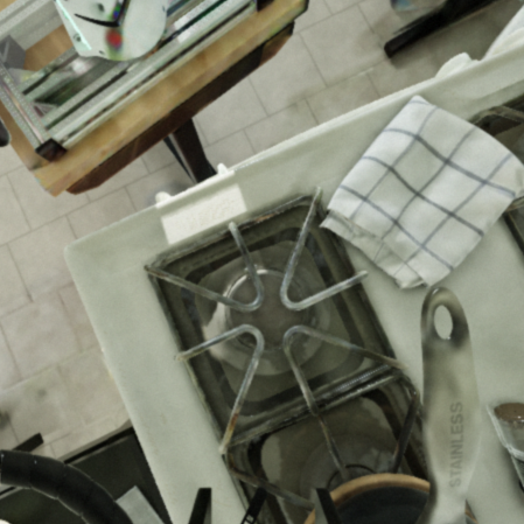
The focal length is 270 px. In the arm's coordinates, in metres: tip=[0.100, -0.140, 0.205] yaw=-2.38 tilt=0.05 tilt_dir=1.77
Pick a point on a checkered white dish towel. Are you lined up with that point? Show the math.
Checkered white dish towel: pixel (399, 203)
Where the gripper would land: (259, 394)
Error right in the picture: about 0.146 m
Error up in the picture: about 0.211 m
Picture right, in the arm's axes = (cos(yaw), sin(yaw)) = (cos(-2.38), sin(-2.38)) = (-0.724, -0.690)
Picture up, in the arm's axes = (-sin(yaw), cos(yaw)) = (0.690, -0.724)
Move = error right * picture right + error up * picture up = 0.146 * (-0.724, -0.690) + 0.211 * (0.690, -0.724) = (0.040, -0.254) m
New position = tip + move = (0.100, -0.140) + (0.040, -0.254) = (0.140, -0.394) m
Distance to move = sqrt(0.040^2 + (-0.254)^2) = 0.257 m
Lined up (within 0.02 m)? 0.257 >= 0.02, so no
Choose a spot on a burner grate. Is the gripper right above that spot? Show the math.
Burner grate: pixel (416, 407)
Where the gripper would land: (259, 394)
Error right in the picture: about 0.148 m
Error up in the picture: about 0.010 m (measured parallel to the ground, though from here the point appears below the landing spot)
Picture right, in the arm's axes = (cos(yaw), sin(yaw)) = (cos(-2.38), sin(-2.38)) = (-0.724, -0.690)
Picture up, in the arm's axes = (-sin(yaw), cos(yaw)) = (0.690, -0.724)
Move = error right * picture right + error up * picture up = 0.148 * (-0.724, -0.690) + 0.010 * (0.690, -0.724) = (-0.100, -0.109) m
New position = tip + move = (0.100, -0.140) + (-0.100, -0.109) = (0.000, -0.249) m
Distance to move = sqrt((-0.100)^2 + (-0.109)^2) = 0.148 m
Lined up (within 0.02 m)? 0.148 >= 0.02, so no
